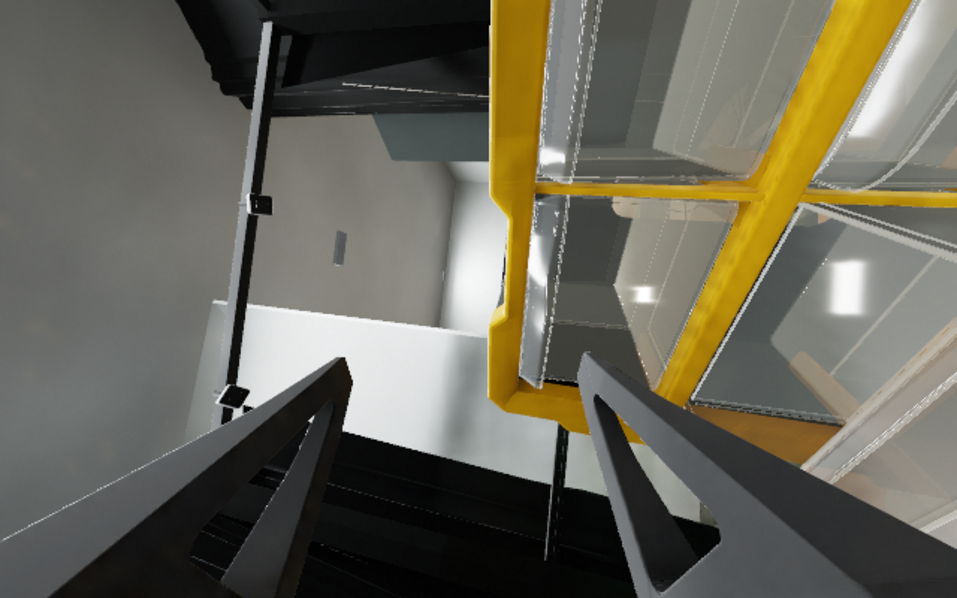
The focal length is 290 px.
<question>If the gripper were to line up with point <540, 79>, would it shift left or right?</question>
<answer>right</answer>
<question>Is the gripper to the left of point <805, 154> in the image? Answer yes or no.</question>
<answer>yes</answer>
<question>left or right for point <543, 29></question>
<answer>right</answer>
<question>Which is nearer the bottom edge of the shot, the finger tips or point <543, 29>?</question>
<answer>the finger tips</answer>
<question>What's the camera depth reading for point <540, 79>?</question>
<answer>approx. 9.8 cm</answer>
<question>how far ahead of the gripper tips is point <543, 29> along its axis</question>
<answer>approx. 4.2 cm</answer>
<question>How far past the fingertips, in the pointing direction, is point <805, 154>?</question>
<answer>approx. 2.4 cm</answer>
